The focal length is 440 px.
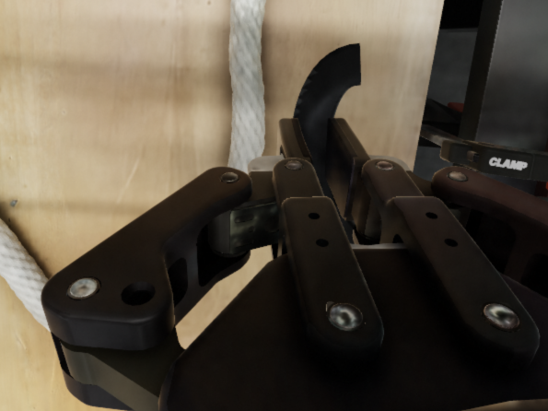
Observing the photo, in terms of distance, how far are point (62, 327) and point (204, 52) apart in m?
0.188

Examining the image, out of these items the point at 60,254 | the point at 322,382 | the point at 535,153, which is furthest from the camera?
the point at 60,254

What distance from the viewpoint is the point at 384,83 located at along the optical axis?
251 millimetres

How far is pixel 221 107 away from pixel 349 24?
0.085 meters

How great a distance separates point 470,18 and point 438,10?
16.0 cm

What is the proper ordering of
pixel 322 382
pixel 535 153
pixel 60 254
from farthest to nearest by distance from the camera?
pixel 60 254, pixel 535 153, pixel 322 382

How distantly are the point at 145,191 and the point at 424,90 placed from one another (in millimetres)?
175

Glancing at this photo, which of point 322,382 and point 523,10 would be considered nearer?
point 322,382

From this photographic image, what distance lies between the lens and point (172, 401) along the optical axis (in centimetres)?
6.8

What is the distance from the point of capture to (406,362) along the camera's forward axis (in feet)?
0.245

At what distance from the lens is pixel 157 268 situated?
0.281 ft

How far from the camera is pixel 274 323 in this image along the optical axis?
8.0 centimetres

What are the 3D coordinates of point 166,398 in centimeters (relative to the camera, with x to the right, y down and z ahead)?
(-1.7, 2.9, 6.9)

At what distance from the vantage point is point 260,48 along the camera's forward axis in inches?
8.80

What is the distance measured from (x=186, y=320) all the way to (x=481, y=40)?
249 millimetres

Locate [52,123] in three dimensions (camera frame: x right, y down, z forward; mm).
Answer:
(-126, -47, 238)

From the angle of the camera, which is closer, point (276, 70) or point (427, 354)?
point (427, 354)

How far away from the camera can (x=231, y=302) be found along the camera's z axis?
8.6 cm

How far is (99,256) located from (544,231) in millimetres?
99

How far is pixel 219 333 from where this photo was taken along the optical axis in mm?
78

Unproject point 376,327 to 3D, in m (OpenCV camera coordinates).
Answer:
(0.016, 0.019, 0.072)

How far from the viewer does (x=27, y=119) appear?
0.235 metres
